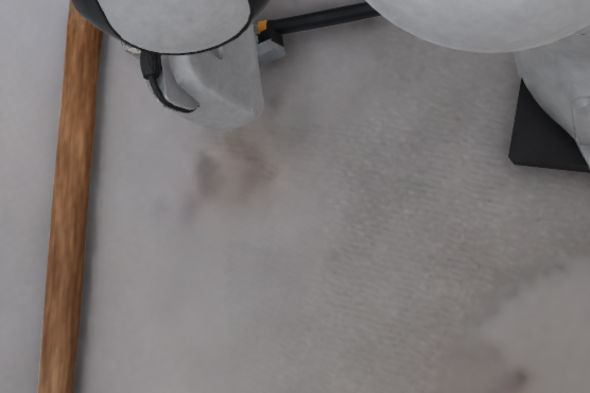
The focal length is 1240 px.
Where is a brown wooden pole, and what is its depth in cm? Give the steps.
Pixel: (71, 203)
Edge pixels: (51, 214), (86, 217)
Span in pixels = √((86 - 51)² + (217 - 214)²) = 35 px
Physical span ≈ 2.3 cm
Distance = focal length · physical span / span in pixels = 1240 · 2.3 / 35 = 81.5 cm
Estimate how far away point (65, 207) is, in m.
0.823
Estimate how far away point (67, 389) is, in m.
0.792
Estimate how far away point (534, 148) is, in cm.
72.7
